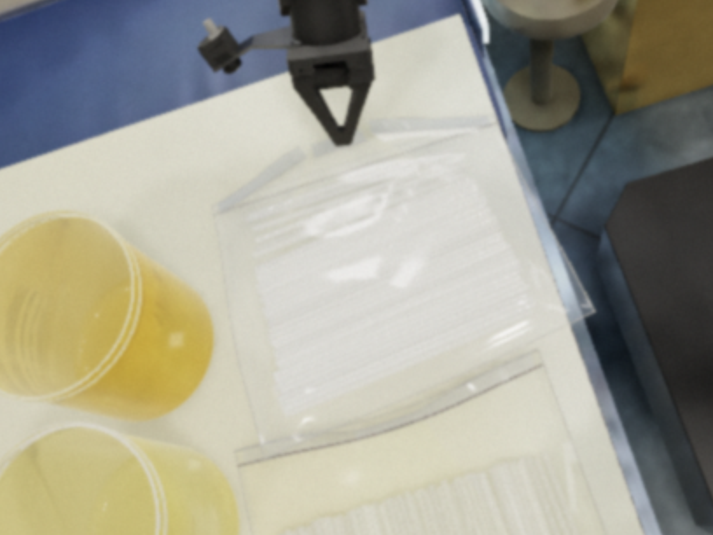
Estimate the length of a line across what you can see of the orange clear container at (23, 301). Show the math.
Actual size ≈ 14.4 cm
Opposite edges: (70, 409), (107, 223)
Apparent size = √((107 − 70)² + (409 − 223)²) = 190 px
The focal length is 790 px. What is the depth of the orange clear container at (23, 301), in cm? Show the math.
Distance = focal length × actual size / apparent size = 790 × 14.4 / 190 = 59.9 cm
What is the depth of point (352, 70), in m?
0.616
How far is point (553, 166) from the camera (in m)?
1.636
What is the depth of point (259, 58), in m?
1.182
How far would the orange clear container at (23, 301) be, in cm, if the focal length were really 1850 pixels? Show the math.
Distance = focal length × actual size / apparent size = 1850 × 14.4 / 190 = 140.2 cm
